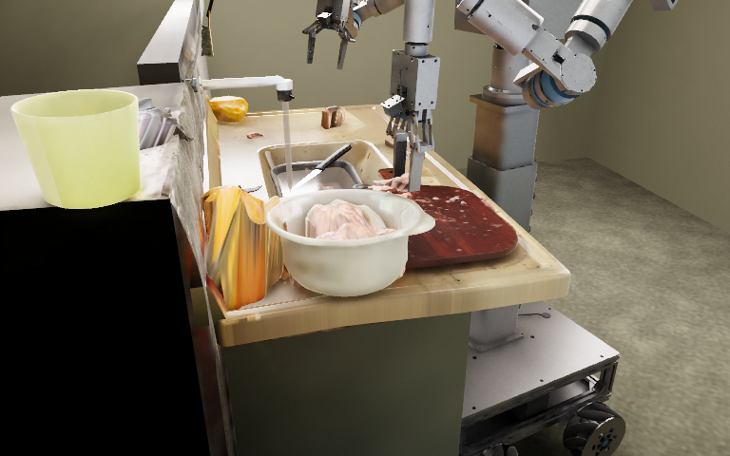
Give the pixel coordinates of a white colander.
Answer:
[340, 276]

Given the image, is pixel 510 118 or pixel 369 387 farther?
pixel 510 118

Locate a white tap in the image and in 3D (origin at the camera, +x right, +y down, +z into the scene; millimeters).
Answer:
[287,84], at (-178, -331, 1349)

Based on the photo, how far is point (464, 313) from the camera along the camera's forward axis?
1.127 meters

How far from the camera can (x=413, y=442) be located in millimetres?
1239

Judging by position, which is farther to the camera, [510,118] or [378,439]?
[510,118]

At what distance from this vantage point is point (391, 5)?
70.03 inches

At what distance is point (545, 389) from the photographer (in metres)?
1.630

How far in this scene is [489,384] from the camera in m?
1.607

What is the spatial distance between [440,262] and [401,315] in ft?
0.429

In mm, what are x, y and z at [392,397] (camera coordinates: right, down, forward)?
(54, 339, 1172)

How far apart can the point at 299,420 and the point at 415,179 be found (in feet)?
1.715

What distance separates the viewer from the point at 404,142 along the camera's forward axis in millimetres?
1025

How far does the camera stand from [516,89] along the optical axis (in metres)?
1.460

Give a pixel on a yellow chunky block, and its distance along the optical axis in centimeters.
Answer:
(225, 110), 187.3 centimeters

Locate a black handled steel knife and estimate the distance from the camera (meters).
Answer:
(328,162), 1.627 meters

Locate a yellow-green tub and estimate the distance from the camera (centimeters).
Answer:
[69, 136], 62.1 centimeters

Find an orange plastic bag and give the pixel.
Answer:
[255, 252]

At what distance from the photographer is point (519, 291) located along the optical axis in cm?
98.0

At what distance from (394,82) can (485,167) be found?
644 millimetres

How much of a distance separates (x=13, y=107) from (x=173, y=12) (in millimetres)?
1778

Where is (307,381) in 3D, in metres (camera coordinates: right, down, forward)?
(-0.108, 0.289, 1.104)

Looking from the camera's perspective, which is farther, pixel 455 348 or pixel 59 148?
pixel 455 348
